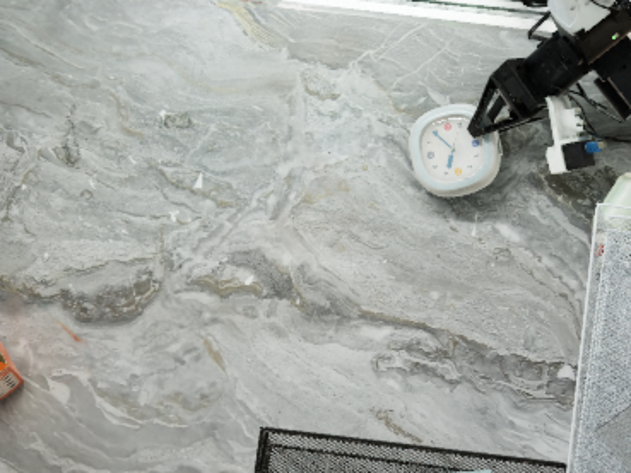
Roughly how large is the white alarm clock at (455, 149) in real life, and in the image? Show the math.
True size ~ 10.6 cm
Edges: (444, 106), (467, 194)
Size in pixels = sqrt((467 - 444)**2 + (194 - 106)**2) = 91 px
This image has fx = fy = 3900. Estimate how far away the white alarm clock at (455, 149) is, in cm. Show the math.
Depth = focal length * true size / size in pixels = 3900 * 10.6 / 91 = 454.3 cm
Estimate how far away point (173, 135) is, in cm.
455.8
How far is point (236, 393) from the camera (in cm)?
450.2
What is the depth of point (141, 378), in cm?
450.7
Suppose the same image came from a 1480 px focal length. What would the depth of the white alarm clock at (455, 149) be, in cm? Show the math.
Depth = focal length * true size / size in pixels = 1480 * 10.6 / 91 = 172.4 cm
